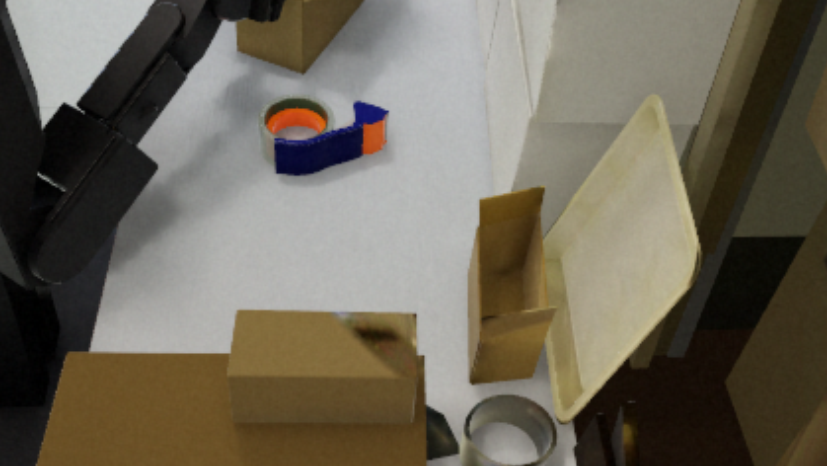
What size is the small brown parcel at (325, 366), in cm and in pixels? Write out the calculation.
Physical size ~ 16.0 cm
Edges: (228, 365), (417, 368)
Size in pixels = sqrt((417 - 228)**2 + (368 - 365)**2) = 189 px
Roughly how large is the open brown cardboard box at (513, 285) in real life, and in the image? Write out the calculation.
Physical size ~ 20.5 cm
Edges: (513, 192), (513, 381)
Size in pixels = 381 - 192 = 189 px
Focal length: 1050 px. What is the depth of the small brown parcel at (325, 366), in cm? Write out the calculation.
Distance from the camera = focal length * physical size / size in pixels = 1050 * 16.0 / 189 = 88.9 cm
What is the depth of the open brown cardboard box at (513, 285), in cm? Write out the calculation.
Distance from the camera = focal length * physical size / size in pixels = 1050 * 20.5 / 189 = 113.9 cm
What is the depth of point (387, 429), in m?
0.948
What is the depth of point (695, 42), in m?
1.086
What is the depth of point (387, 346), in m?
0.922
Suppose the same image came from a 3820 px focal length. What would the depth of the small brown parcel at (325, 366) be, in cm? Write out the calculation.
Distance from the camera = focal length * physical size / size in pixels = 3820 * 16.0 / 189 = 323.4 cm
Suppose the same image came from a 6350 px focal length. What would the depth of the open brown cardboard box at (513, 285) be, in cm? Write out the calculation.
Distance from the camera = focal length * physical size / size in pixels = 6350 * 20.5 / 189 = 688.8 cm
